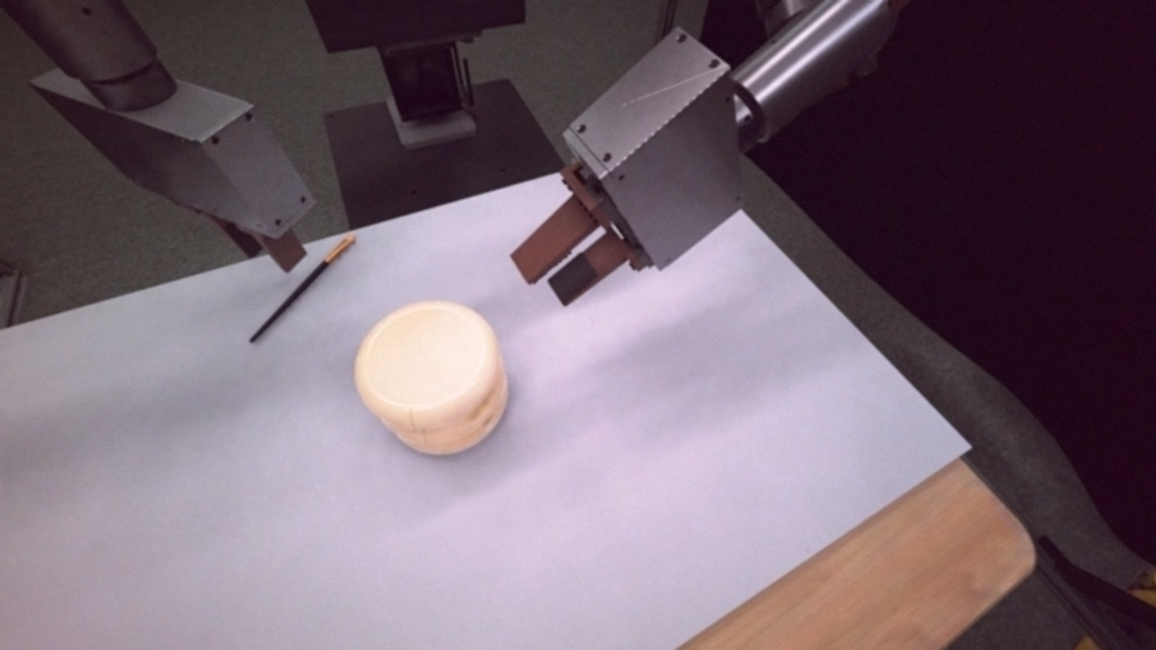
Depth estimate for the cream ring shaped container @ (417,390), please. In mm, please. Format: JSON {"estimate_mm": 290}
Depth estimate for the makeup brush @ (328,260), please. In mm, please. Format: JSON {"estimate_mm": 459}
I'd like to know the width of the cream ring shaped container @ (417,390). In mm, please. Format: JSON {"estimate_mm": 123}
